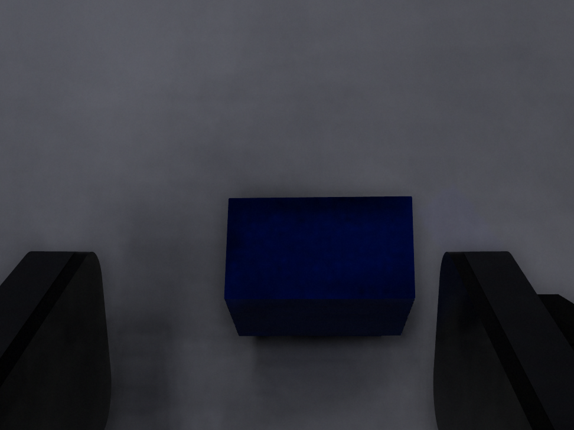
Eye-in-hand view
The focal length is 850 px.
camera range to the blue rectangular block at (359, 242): 94 mm.
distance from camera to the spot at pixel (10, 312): 78 mm.
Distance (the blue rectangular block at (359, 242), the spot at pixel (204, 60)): 52 mm.
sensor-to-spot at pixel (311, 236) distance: 94 mm.
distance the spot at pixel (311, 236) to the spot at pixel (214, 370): 31 mm.
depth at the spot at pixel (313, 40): 134 mm.
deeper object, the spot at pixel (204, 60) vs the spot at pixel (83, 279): The spot at pixel (204, 60).
